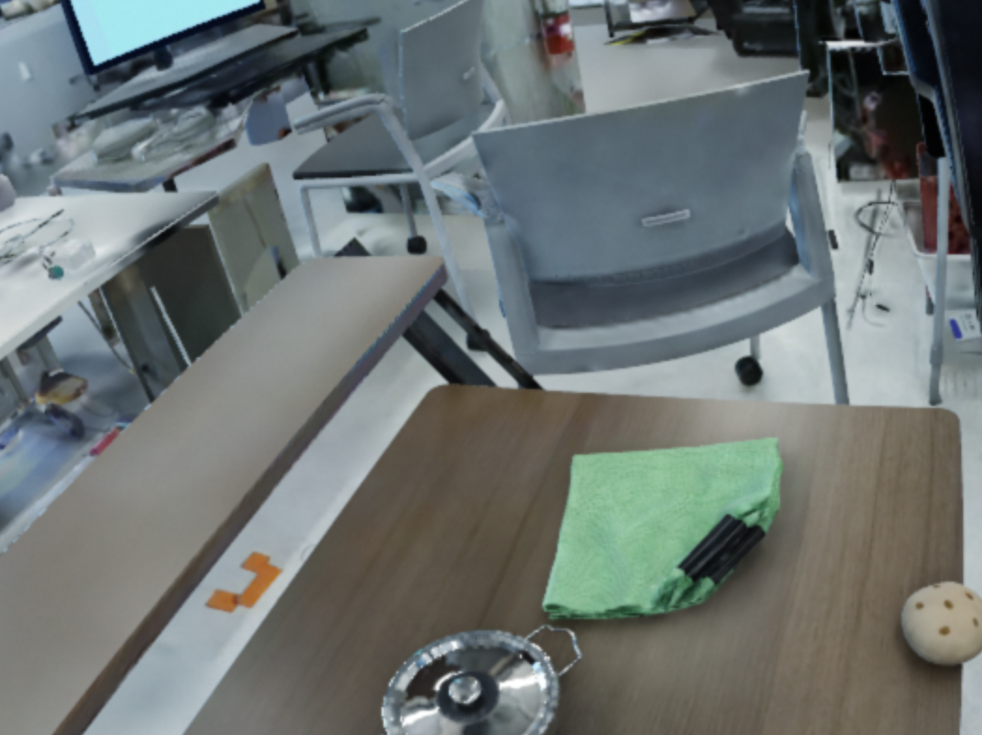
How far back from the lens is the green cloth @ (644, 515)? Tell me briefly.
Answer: 59.5 cm, roughly.
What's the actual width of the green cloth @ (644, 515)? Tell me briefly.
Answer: Just about 14.0 cm.
